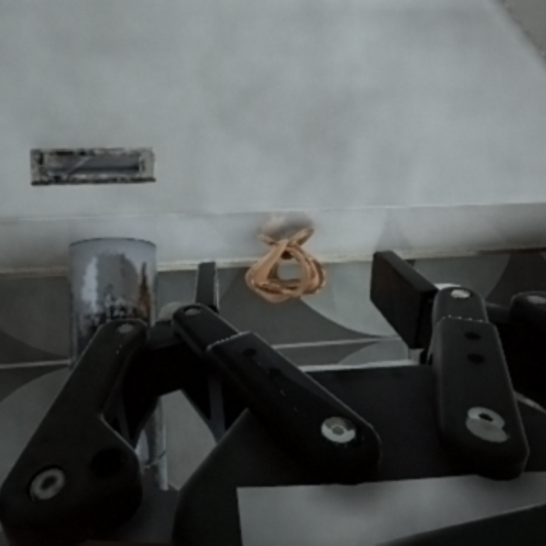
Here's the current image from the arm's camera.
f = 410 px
### how far is the spot at pixel [200, 153] off the gripper centerline, left or right?
[A] right 0.036 m
[B] left 0.036 m
[B] left 0.036 m

### If we only count the gripper's forward direction, how far is the spot at pixel [200, 153] from the fingertips?
[A] 0.022 m
[B] 0.042 m
[B] 0.042 m

### To aim straight at the spot at pixel [200, 153], how far up or down in the tool frame should the gripper travel?
[A] down 0.041 m
[B] up 0.041 m
[B] up 0.041 m

